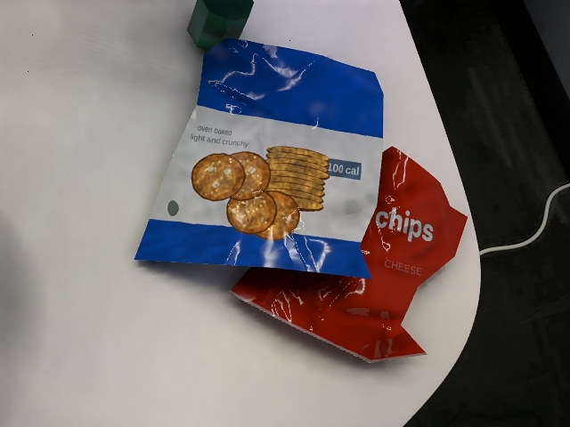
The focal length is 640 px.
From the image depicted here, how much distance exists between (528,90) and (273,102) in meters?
1.55

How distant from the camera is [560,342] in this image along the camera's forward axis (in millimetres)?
1472

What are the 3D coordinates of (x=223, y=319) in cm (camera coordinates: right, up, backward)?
(-3.7, -6.5, -39.0)

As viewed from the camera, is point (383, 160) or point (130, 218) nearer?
point (130, 218)

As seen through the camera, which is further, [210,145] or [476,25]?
[476,25]

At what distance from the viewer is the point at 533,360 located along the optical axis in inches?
56.04

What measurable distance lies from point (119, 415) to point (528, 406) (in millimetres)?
1230

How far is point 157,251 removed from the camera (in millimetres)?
380

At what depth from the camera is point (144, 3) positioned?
46.6 centimetres

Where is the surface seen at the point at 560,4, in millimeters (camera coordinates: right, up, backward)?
(721, 549, -1674)

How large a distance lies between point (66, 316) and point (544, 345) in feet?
4.35

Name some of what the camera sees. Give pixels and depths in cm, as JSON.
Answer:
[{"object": "blue snack bag", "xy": [284, 138], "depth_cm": 41.7}]

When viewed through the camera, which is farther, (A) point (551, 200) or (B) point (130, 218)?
(A) point (551, 200)

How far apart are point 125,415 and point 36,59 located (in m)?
0.23

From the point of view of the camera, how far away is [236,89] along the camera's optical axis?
1.442ft

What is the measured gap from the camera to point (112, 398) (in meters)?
0.35

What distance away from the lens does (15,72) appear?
40.8 cm

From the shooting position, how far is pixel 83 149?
403mm
